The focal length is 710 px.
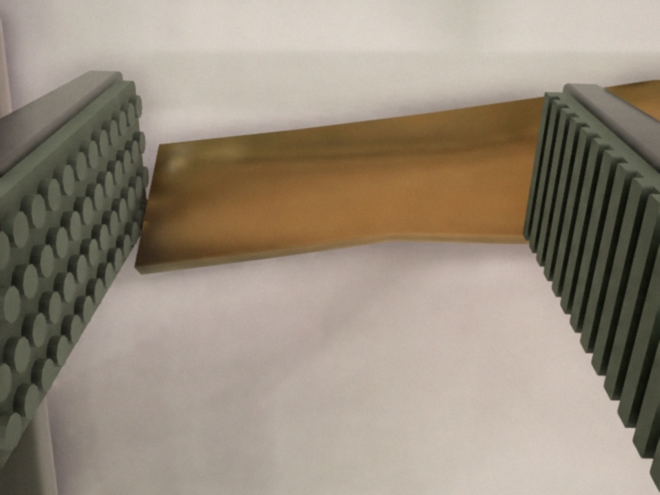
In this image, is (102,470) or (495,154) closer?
(495,154)

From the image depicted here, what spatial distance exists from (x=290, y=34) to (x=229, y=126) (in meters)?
0.019

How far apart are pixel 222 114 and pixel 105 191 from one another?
4.5 cm

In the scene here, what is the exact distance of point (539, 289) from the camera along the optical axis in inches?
5.56

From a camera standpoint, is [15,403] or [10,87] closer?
[15,403]

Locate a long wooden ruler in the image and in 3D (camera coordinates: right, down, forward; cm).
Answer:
(389, 161), at (0.9, -1.4, 11.1)

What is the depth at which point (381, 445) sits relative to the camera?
0.143 m

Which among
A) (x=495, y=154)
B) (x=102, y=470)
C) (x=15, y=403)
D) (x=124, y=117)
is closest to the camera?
(x=15, y=403)

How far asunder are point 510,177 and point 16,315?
0.078 m

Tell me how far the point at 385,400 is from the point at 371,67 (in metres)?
0.064

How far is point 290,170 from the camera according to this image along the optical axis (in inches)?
4.26

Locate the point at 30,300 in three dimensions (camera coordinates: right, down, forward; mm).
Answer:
(-28, 5, 67)

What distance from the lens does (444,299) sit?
139mm

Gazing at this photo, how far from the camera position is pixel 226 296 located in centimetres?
13.2

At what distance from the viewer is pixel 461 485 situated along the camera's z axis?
0.486 ft

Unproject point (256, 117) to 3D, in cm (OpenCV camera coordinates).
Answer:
(-1.3, -2.3, 12.6)

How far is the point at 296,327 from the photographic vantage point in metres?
0.136

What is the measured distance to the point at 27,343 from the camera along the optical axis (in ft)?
0.209
